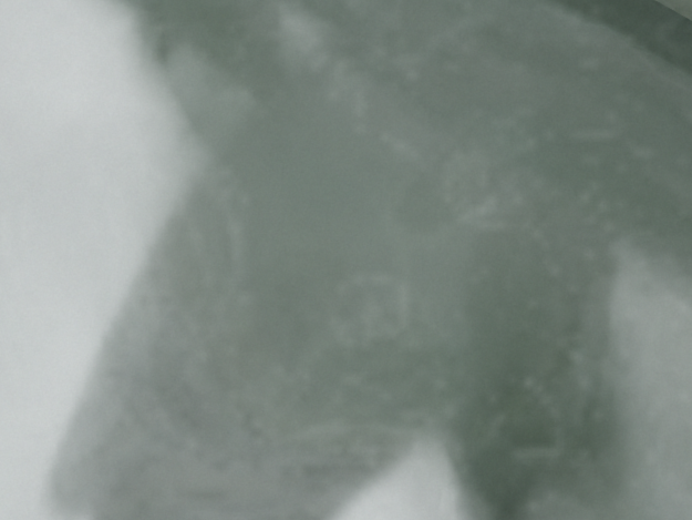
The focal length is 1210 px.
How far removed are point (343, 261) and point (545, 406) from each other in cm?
3.1

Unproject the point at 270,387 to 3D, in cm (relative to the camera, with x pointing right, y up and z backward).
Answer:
(-0.8, -1.4, -13.3)

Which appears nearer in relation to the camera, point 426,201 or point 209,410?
point 209,410

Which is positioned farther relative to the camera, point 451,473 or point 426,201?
point 426,201

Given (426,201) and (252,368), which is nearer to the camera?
(252,368)

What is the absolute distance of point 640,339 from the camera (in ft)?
0.546

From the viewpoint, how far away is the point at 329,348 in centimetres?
14.0

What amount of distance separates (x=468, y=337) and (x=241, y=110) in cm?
4.9

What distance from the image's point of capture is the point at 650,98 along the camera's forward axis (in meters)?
0.210

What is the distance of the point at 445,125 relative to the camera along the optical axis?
181 millimetres

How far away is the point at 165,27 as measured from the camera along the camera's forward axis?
17.5 centimetres

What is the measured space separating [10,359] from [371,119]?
6.4 cm

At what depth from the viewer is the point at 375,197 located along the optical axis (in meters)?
0.164

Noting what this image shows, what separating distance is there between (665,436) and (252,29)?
8.6cm

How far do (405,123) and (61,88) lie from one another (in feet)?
0.161

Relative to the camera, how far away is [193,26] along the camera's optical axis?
179 mm

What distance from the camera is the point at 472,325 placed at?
0.486 ft

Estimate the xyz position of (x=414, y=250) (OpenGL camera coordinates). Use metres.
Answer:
(0.009, 0.001, -0.157)

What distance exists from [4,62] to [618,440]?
0.099 metres

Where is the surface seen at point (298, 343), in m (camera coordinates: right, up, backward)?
(-0.005, -0.010, -0.139)

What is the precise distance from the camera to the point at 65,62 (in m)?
0.170
